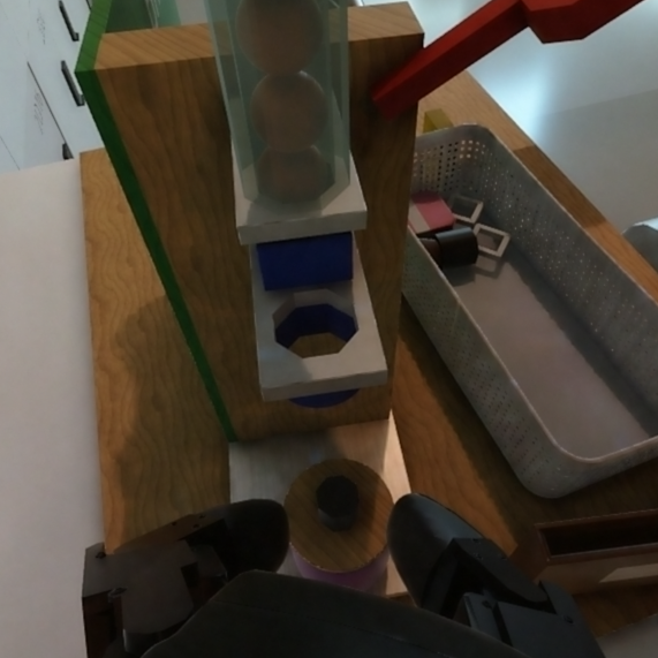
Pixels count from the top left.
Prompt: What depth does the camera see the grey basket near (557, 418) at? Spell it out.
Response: three hundred nineteen millimetres

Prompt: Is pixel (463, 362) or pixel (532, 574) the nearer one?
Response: pixel (532, 574)

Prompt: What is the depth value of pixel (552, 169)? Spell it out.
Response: four hundred fifty-six millimetres

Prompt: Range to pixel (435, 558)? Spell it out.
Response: one hundred forty-two millimetres

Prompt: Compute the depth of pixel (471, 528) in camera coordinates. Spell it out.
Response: one hundred fifty-one millimetres

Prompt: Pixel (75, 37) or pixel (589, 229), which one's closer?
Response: pixel (589, 229)

